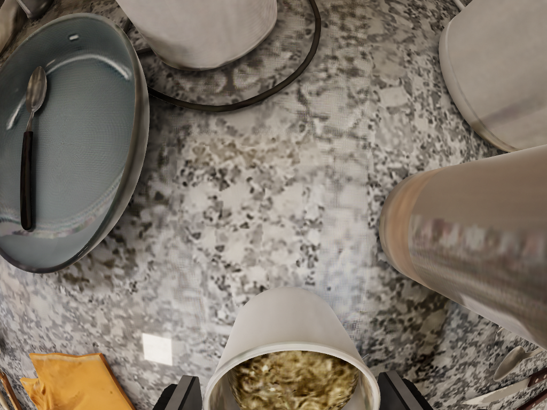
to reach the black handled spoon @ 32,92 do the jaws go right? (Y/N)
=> N
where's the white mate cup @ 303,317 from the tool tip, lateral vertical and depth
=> 0.6cm to the right / 3.7cm up / 0.6cm forward
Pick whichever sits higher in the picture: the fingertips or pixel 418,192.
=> pixel 418,192
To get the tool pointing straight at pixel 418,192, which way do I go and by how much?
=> 6.7cm to the right / 9.5cm up
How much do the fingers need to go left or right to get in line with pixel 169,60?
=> 7.8cm to the left
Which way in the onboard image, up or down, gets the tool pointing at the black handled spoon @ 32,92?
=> up
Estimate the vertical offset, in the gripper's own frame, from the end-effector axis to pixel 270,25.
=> 21.1cm up
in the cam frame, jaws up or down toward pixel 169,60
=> up
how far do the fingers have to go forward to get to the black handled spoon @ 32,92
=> approx. 4.8cm
